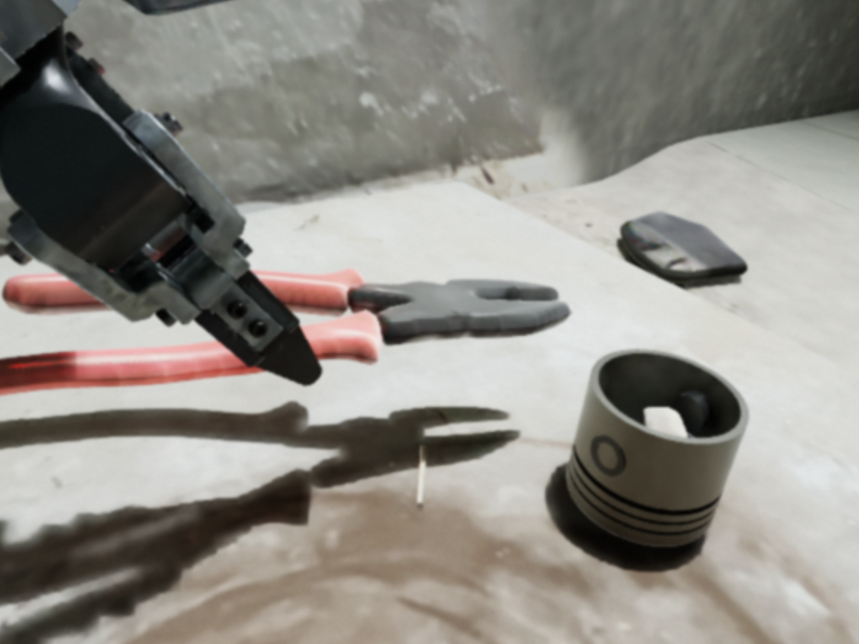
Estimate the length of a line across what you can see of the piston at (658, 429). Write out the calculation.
True span ≈ 7.8 cm
Edge pixels: (622, 537), (683, 357)
Apparent span = √((683 - 622)² + (537 - 357)²) = 190 px
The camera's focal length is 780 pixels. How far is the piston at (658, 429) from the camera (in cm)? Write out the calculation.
Depth = focal length · true span / apparent span = 780 · 7.8 / 190 = 32.0 cm
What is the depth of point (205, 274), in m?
0.198
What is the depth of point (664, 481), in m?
0.283
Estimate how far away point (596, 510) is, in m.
0.301
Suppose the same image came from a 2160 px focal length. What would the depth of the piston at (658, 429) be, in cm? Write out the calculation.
Depth = focal length · true span / apparent span = 2160 · 7.8 / 190 = 88.7 cm
